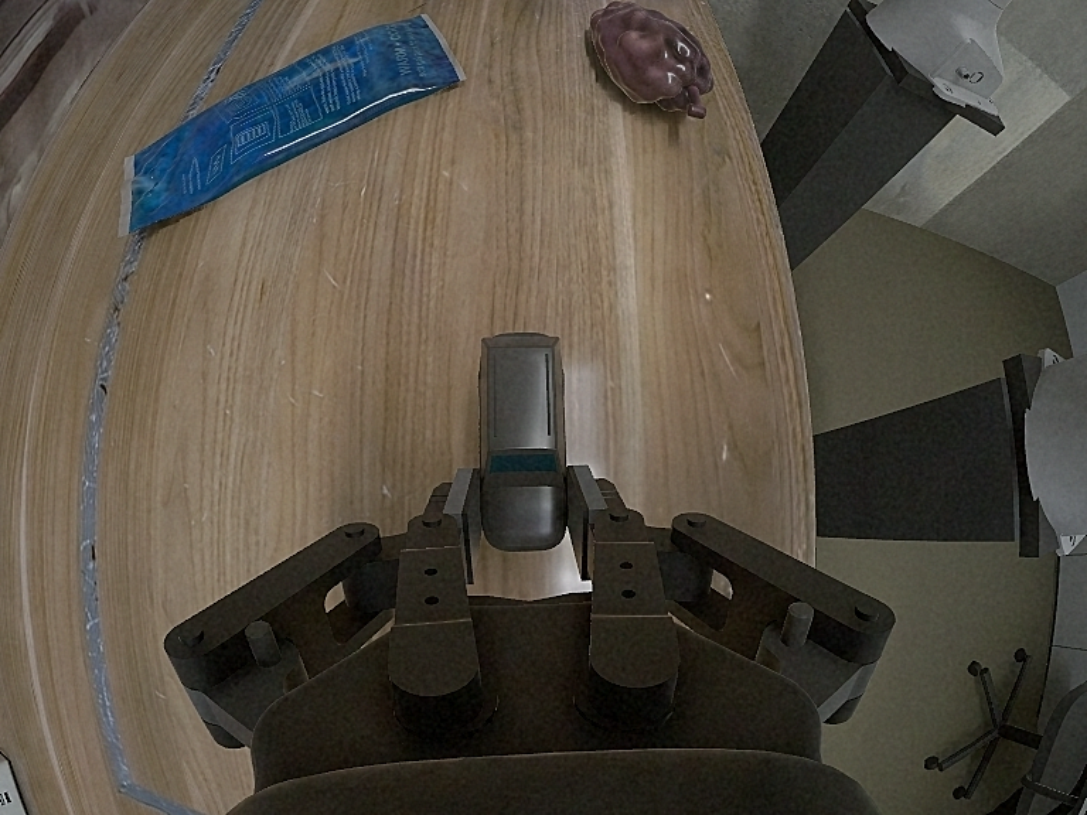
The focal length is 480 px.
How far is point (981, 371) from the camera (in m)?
1.259
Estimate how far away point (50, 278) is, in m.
0.245
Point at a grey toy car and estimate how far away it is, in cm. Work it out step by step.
Location: (524, 416)
Opposite edges: (520, 332), (525, 551)
Size in the image = sqrt((525 - 520)**2 + (551 - 332)**2) = 219 px
Physical size ~ 7.2 cm
Depth = focal length * physical size / size in the image = 480 * 7.2 / 219 = 15.8 cm
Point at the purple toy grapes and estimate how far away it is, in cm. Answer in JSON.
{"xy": [651, 50], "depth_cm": 24.0}
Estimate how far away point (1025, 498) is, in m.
0.249
